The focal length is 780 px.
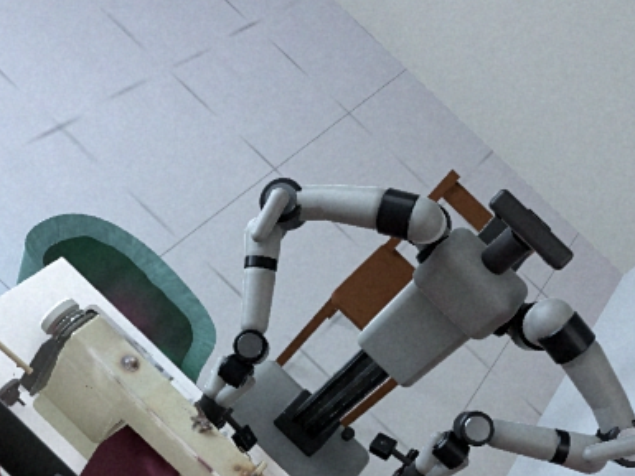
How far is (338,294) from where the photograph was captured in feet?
7.860

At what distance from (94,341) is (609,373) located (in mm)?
922

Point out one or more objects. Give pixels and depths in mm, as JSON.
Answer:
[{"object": "cream sewing machine", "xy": [84, 361], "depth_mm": 1367}]

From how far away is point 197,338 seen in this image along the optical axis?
6.469ft

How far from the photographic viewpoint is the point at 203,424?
1351 mm

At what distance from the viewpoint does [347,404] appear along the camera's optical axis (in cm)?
208.2

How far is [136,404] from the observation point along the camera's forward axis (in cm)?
134.7

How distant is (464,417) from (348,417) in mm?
1298

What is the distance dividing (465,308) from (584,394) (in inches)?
10.68

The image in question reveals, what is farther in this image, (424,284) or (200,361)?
(200,361)

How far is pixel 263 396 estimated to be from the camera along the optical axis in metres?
2.369

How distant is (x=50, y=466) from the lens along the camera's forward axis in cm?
43.0

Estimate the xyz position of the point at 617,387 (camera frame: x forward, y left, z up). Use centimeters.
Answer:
(138.5, -54.3, -27.0)

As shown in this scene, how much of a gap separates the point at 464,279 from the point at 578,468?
40.5 cm

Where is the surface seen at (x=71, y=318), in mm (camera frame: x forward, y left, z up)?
(1396, 441, -145)

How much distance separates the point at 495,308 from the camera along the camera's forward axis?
1.471m

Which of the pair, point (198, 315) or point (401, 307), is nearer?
point (401, 307)

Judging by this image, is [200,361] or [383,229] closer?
[383,229]
